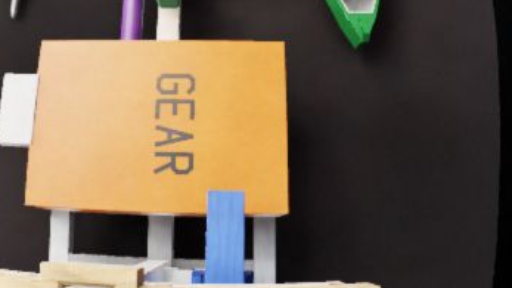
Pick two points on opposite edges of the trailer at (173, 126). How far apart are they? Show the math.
True span ≈ 14.1 cm
Opposite edges: (28, 162), (286, 99)
Span in pixels = √((286 - 28)² + (162 - 99)²) = 266 px
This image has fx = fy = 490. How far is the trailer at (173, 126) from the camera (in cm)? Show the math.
Depth = focal length · true span / span in pixels = 490 · 14.1 / 266 = 26.0 cm
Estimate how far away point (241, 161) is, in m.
0.243
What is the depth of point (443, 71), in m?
0.339
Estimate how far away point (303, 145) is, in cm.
32.2
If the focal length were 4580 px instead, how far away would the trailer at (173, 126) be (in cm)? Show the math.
Depth = focal length · true span / span in pixels = 4580 · 14.1 / 266 = 242.8 cm
